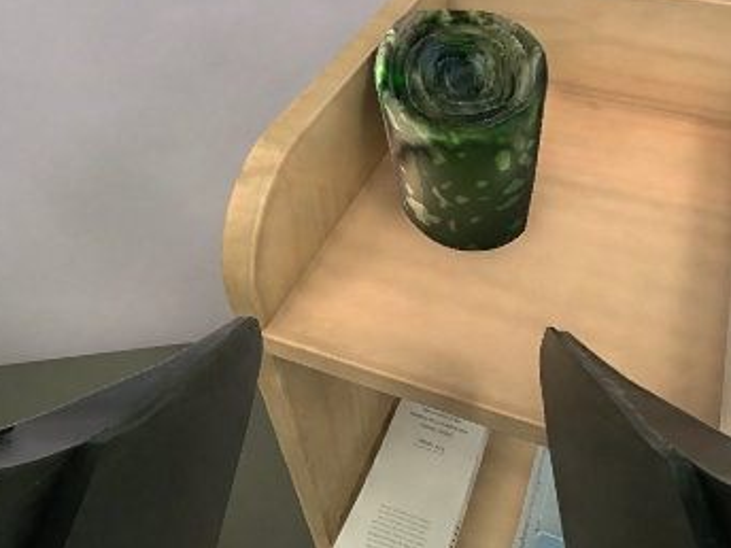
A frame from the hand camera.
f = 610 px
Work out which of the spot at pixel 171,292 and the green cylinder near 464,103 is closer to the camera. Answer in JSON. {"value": "green cylinder near 464,103"}
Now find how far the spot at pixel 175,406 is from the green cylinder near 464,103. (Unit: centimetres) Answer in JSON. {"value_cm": 15.6}
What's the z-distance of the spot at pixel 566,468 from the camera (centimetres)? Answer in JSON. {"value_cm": 12.6}
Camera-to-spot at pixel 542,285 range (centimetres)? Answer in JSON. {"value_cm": 21.9}
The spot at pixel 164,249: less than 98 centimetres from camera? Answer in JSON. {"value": true}
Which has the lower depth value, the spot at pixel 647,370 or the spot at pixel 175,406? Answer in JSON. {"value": "spot at pixel 175,406"}
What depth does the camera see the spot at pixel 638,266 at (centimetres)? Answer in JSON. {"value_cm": 22.2}
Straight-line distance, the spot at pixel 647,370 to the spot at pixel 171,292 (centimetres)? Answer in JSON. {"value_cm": 57.8}
